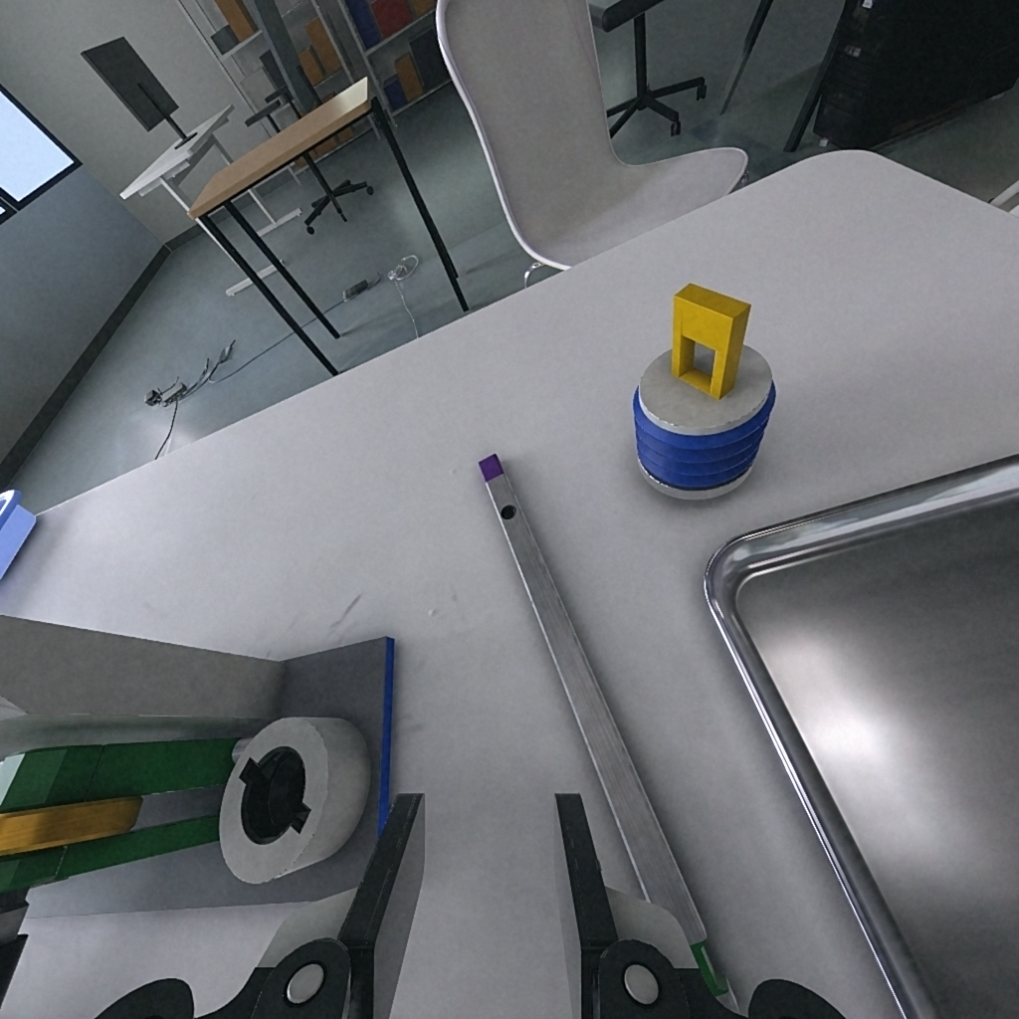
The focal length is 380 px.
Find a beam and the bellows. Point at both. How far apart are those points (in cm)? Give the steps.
Beam: pixel (652, 850), depth ≈ 13.6 cm
Bellows: pixel (695, 387), depth ≈ 15.8 cm
Gap in the image plane ≈ 17.6 cm
Depth gap = 15.8 − 13.6 = 2.2 cm
Straight-line distance = √(gap in the image plane² + depth gap²) = √(17.6² + 2.2²) = 17.7 cm
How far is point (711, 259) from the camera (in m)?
0.287
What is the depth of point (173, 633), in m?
0.291
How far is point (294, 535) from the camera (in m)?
0.298
